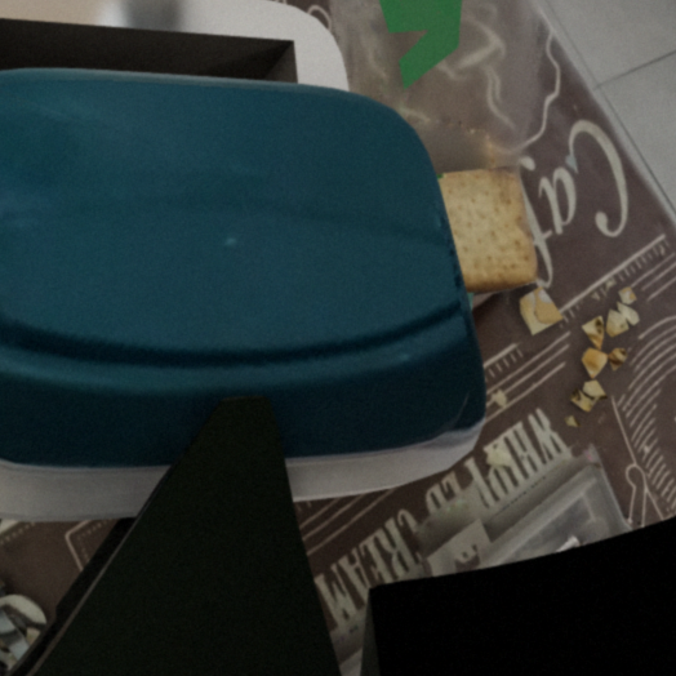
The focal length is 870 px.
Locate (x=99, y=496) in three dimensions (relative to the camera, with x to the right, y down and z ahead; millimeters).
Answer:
(-53, 33, 197)

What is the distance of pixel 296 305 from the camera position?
0.22 meters

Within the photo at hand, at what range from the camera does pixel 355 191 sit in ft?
0.78

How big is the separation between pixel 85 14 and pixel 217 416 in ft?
0.50

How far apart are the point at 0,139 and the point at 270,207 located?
7.1cm

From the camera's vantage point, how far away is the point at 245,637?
0.590ft

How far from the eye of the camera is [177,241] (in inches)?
8.36

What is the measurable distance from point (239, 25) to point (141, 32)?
0.04 m

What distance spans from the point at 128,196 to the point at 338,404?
0.07 meters

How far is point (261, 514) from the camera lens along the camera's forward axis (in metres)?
0.20

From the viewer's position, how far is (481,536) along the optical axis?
39.8 cm

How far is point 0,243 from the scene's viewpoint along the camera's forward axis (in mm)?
195

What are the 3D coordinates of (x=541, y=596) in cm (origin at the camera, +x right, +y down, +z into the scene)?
(0.4, 0.4, 1.8)

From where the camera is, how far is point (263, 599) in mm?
186

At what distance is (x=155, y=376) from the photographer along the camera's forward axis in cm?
20.2

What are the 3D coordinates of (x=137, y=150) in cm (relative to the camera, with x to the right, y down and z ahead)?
(-5.2, -4.8, 21.5)
